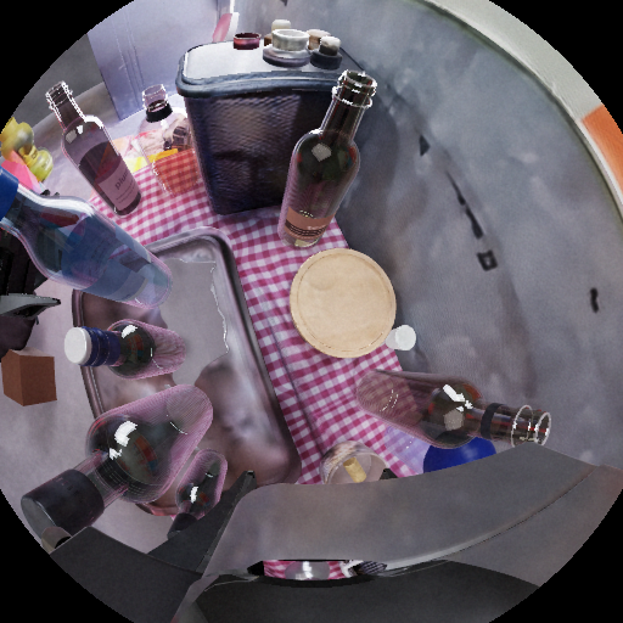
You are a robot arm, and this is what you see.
(1) In this picture, how far from the camera is the small bottle seen at (200, 483)? (Unit: cm) Roughly is fine. Say it as you would aloud.
Solution: twenty centimetres
(2) Is it more than 4.3 centimetres from the camera to pixel (250, 481)?
Solution: yes
(3) Does the clear bottle seen at (111, 265) appear closer to the camera than pixel (117, 178) in this picture?
Solution: yes
(4) I'd like to know the distance between the clear bottle seen at (111, 265) and the small bottle seen at (200, 483). (Unit: cm) Roughly is fine. Say it as you would aloud.
Solution: twenty-three centimetres
